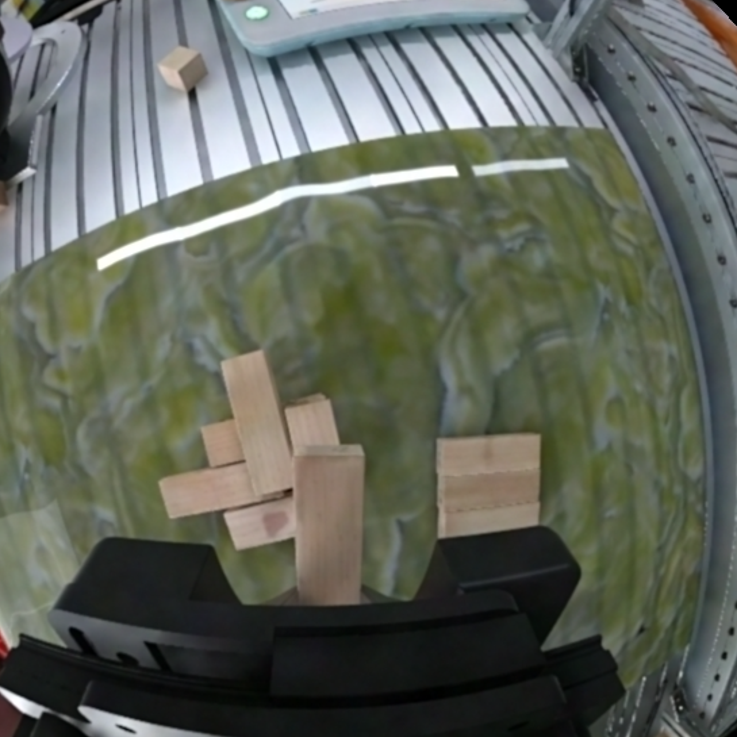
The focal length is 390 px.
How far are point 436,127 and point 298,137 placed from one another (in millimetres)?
116

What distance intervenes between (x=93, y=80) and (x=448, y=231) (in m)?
0.406

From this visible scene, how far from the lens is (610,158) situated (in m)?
0.301

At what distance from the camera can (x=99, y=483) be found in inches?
9.32

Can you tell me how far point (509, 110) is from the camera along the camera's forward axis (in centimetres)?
30.5

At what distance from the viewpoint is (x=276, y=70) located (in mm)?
287

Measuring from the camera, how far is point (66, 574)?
0.736 ft

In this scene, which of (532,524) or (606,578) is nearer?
(532,524)

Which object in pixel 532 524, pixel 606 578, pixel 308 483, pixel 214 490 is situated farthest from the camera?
pixel 606 578

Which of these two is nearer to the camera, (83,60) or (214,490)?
(214,490)

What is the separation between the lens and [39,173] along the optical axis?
9.80 inches

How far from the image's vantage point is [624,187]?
29.9 cm

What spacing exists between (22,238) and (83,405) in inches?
7.26

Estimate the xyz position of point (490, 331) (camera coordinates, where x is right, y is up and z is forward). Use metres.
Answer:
(0.089, 0.027, 0.273)

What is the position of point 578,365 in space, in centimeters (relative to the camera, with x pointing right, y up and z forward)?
(16.8, 0.5, 27.9)

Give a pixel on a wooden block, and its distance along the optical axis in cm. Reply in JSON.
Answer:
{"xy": [338, 580], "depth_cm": 12.8}

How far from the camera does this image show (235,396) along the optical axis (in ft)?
0.638

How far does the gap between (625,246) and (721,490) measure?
274 millimetres
